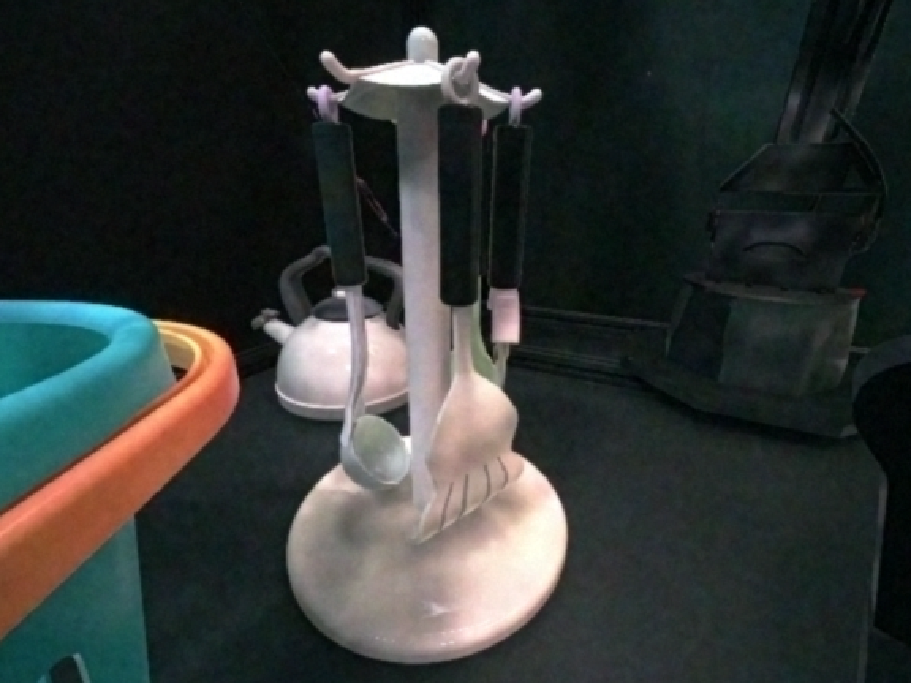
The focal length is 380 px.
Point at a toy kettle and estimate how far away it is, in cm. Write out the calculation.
Pixel: (323, 350)
Edges: (285, 268), (325, 420)
Apparent size = sqrt((325 - 285)^2 + (420 - 268)^2) = 157 px
Real size: about 12.3 cm
Distance from the camera = focal length * real size / apparent size = 380 * 12.3 / 157 = 29.8 cm
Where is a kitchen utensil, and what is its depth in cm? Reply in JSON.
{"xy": [510, 217], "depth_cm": 14.5}
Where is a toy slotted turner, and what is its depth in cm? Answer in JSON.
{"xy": [475, 418], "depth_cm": 14.3}
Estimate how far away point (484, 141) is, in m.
0.164
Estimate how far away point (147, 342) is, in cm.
7.1
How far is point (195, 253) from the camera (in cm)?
32.6
